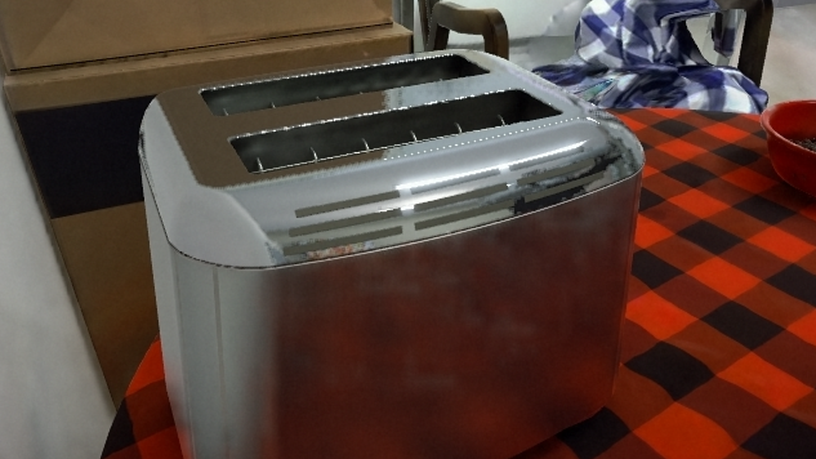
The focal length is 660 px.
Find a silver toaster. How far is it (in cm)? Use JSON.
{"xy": [306, 290], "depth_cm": 23.0}
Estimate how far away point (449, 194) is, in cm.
24.1
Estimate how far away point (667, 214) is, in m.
0.584
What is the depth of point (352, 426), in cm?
27.1
